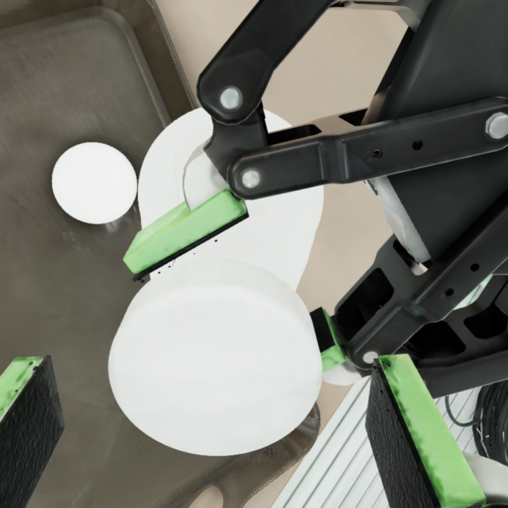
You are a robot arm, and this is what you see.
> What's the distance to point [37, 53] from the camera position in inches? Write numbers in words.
Ten inches
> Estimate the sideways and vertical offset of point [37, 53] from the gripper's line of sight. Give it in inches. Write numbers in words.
Left by five inches, up by three inches
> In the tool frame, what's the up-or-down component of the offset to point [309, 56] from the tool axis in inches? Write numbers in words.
Up by three inches
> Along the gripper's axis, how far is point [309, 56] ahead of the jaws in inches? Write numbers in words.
Twelve inches
